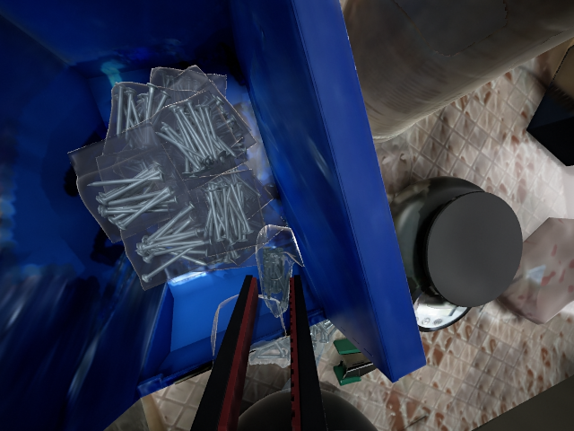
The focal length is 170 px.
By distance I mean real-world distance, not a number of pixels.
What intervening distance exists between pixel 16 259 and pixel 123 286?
0.054m

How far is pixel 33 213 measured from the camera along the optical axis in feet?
0.280

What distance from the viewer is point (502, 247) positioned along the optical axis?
0.569 feet

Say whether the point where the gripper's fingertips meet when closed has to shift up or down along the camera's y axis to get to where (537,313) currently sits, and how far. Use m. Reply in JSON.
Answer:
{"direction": "down", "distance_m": 0.081}

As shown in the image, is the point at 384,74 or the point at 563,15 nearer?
the point at 563,15

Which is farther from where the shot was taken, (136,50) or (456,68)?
(136,50)

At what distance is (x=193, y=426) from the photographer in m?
0.061

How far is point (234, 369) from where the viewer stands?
7.6 cm

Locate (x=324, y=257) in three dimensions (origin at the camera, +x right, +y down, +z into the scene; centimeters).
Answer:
(1.8, 2.0, 8.3)

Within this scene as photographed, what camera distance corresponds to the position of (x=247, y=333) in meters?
0.095

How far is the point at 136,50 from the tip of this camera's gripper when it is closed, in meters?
0.217

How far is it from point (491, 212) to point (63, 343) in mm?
326

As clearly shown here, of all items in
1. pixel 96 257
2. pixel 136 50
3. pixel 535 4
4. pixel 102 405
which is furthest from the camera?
pixel 136 50

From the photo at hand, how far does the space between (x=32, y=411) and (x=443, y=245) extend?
0.268m

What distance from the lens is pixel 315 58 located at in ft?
0.141

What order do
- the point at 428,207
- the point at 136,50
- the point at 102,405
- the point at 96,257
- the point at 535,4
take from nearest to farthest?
the point at 535,4
the point at 102,405
the point at 96,257
the point at 136,50
the point at 428,207

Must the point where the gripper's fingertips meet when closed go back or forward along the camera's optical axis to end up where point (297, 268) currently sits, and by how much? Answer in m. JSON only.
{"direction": "forward", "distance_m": 0.050}

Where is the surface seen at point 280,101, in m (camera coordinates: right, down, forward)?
(-0.003, -0.050, 0.074)

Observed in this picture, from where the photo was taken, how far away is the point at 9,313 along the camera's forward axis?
0.224 feet

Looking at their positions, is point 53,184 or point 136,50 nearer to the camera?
point 53,184

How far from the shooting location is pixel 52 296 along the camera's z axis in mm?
82

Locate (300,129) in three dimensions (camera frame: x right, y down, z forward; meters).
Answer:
(0.005, -0.031, 0.061)

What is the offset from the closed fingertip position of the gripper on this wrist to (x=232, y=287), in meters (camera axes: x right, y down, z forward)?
(-0.044, 0.017, 0.045)

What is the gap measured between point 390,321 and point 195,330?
16.4cm

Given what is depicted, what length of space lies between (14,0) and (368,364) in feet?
1.265

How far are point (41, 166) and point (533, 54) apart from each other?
0.262m

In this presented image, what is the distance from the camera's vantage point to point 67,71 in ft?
0.431
